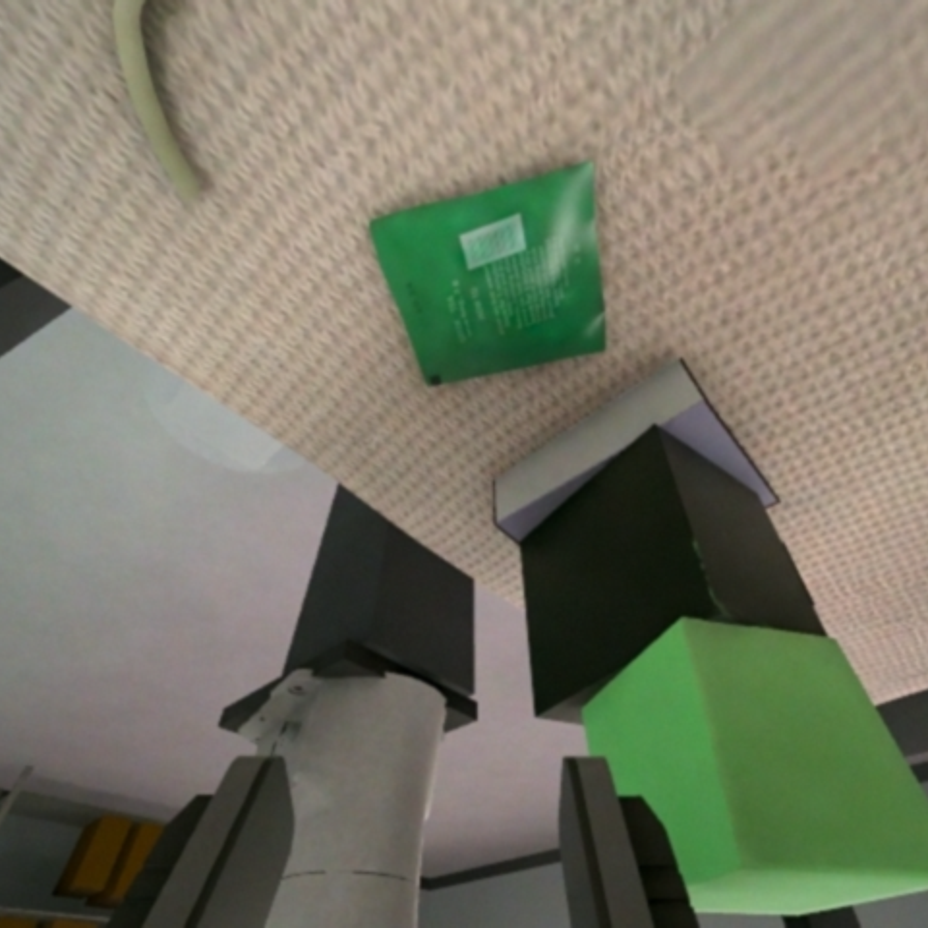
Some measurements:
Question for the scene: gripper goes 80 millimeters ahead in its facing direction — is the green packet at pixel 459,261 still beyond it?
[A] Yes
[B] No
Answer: A
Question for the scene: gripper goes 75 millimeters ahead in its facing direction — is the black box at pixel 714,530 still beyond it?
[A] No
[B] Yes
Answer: B
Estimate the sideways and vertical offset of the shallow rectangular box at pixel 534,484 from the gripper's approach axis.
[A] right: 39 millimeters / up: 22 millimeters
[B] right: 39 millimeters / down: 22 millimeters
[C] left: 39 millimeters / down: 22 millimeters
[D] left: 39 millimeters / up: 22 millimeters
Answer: B
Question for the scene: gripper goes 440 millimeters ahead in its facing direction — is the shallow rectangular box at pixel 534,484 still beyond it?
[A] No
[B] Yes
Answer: A
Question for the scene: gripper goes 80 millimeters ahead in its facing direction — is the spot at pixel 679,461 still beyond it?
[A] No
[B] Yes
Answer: B
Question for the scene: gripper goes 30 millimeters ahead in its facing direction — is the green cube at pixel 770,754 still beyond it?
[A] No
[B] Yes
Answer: B
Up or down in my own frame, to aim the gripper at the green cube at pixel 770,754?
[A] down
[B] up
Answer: A
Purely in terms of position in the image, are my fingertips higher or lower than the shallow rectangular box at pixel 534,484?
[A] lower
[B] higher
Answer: A
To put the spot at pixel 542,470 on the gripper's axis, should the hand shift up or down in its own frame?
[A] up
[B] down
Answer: B
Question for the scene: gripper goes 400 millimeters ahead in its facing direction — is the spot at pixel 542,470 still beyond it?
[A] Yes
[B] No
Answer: B
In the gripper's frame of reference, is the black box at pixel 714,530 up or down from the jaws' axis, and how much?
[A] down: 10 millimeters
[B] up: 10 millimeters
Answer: A
